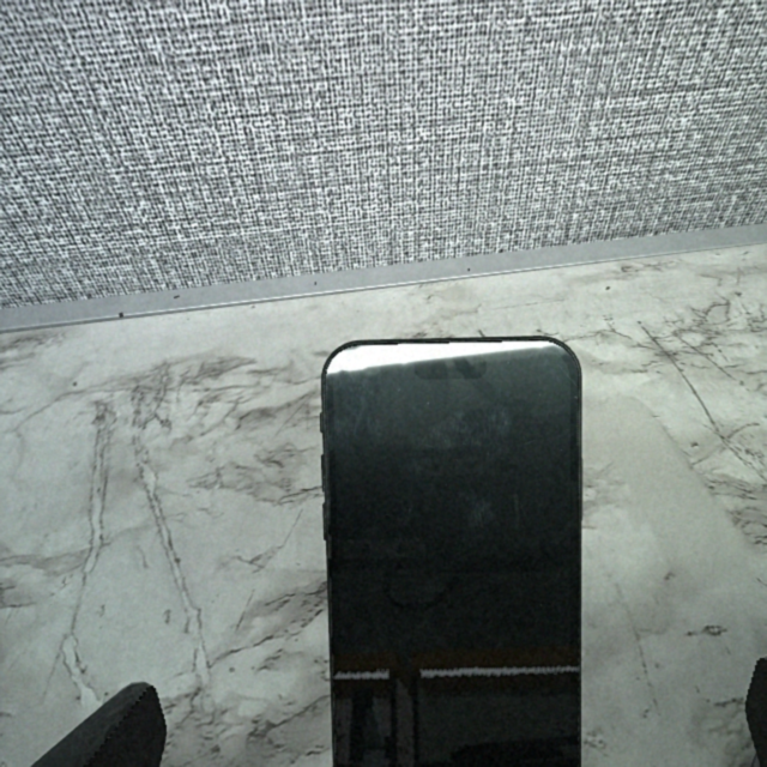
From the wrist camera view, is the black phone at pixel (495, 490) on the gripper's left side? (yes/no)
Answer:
No
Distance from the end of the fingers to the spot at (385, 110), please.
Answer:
38.3 centimeters
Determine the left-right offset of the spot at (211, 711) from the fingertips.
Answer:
Left 8.9 centimeters
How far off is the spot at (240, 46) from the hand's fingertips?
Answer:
38.3 centimeters
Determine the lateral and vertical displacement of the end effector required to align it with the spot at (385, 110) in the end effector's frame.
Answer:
Left 1.7 centimeters, up 12.0 centimeters
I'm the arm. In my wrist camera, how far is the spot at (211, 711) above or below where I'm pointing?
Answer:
Down 13.9 centimeters
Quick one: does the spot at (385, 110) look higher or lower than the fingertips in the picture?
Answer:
Higher
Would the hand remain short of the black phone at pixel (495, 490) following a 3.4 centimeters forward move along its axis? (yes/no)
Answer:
Yes
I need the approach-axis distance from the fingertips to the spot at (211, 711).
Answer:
9.9 centimeters
